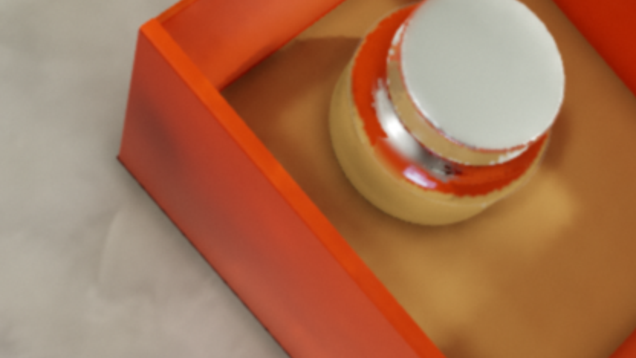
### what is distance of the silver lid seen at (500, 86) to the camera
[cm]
29.6 cm

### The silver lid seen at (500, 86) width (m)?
0.062 m

